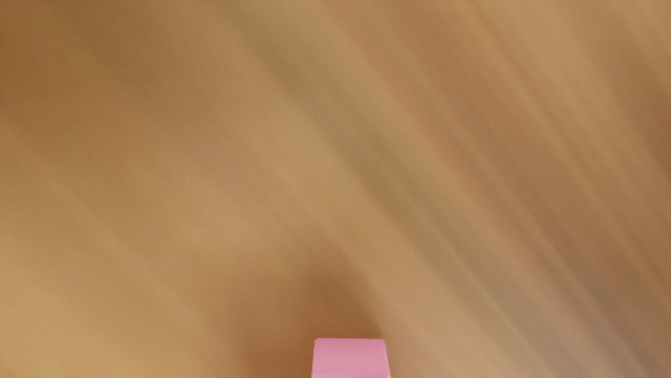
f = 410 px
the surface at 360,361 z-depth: 109 mm.
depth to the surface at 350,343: 116 mm.
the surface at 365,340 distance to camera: 118 mm.
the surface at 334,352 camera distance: 113 mm.
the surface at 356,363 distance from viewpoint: 108 mm.
